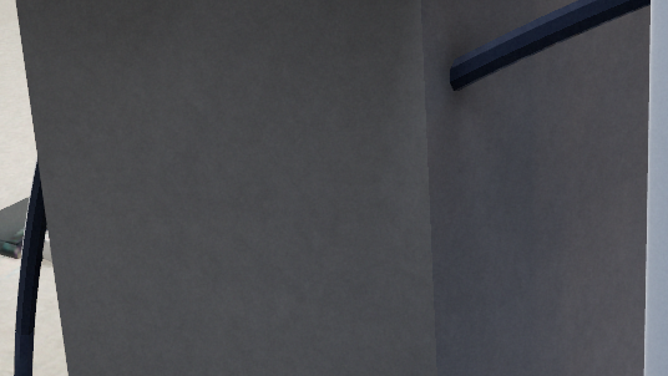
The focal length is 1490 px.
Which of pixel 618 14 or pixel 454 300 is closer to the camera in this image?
pixel 618 14

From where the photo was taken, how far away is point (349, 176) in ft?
1.252

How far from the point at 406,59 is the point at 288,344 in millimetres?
98

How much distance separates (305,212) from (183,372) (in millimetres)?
80

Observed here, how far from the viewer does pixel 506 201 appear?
404 millimetres

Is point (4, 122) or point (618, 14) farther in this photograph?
point (4, 122)

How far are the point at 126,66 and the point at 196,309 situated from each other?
7.4cm

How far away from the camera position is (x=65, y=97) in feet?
1.424

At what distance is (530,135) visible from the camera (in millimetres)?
409

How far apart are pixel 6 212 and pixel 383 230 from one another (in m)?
1.576

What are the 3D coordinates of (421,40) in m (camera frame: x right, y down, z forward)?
(0.021, -0.035, 0.354)

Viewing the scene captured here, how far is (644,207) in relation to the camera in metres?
0.485

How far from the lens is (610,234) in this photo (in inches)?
18.32

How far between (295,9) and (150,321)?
0.121m

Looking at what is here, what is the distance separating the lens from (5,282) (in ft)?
5.724

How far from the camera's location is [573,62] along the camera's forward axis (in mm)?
424

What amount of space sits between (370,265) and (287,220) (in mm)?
27

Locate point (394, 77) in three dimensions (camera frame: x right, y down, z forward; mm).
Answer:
(15, -27, 363)

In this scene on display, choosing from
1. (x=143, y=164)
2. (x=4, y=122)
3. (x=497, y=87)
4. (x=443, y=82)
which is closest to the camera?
(x=443, y=82)

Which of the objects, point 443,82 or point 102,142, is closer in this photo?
point 443,82

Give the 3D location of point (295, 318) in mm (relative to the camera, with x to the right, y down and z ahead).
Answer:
(-10, 36, 410)

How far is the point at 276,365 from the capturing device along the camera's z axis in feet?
1.381

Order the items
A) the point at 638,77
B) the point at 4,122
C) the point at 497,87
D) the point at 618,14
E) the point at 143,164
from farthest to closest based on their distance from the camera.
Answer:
the point at 4,122 > the point at 638,77 > the point at 143,164 > the point at 497,87 > the point at 618,14
